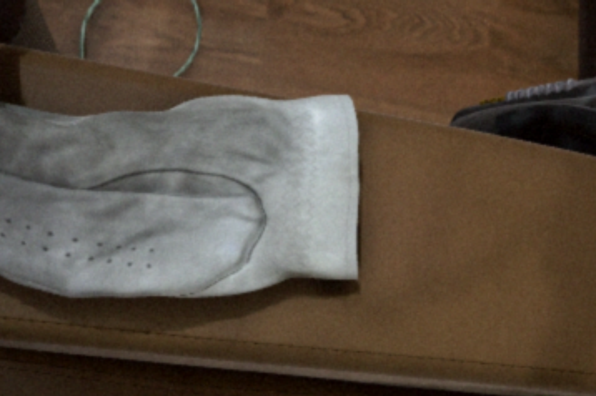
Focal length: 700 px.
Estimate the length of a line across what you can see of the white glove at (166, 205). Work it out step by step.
True span ≈ 6.2 cm
Edge pixels: (165, 295), (169, 110)
Span in pixels = sqrt((169 - 165)^2 + (295 - 110)^2) = 185 px
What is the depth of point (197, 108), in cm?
24.2
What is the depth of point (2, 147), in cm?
20.1
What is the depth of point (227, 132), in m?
0.24
